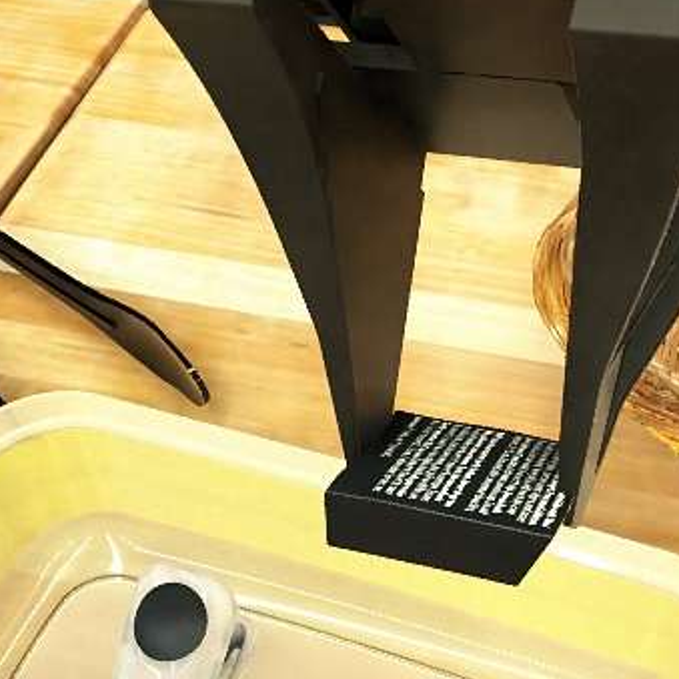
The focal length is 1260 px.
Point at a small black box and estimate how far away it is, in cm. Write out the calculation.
Pixel: (429, 501)
Edges: (340, 471), (564, 519)
Size in pixels = √((564 - 340)² + (519 - 471)²) = 229 px
Actual size ≈ 4.7 cm
Depth = focal length · actual size / size in pixels = 1260 · 4.7 / 229 = 25.9 cm
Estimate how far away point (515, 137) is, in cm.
27.3
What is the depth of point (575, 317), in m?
0.231
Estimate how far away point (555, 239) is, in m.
0.416
